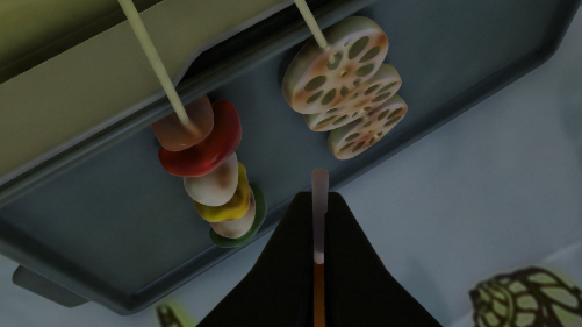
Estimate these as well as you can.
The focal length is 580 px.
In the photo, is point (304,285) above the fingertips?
no

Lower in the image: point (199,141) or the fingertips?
the fingertips

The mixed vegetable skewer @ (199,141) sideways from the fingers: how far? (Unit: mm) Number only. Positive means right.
-49

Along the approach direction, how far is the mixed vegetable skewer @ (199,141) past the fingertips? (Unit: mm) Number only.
110

